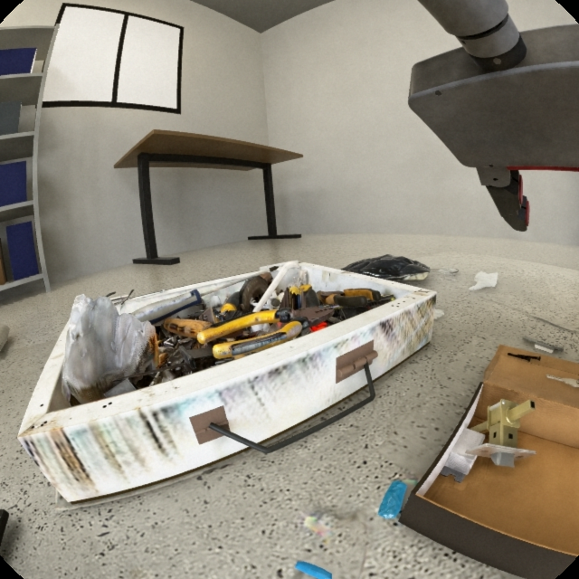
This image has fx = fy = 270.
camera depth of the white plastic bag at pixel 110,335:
0.230 m
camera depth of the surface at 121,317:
0.234 m
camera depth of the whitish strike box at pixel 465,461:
0.144 m
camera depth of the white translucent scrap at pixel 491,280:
0.591 m
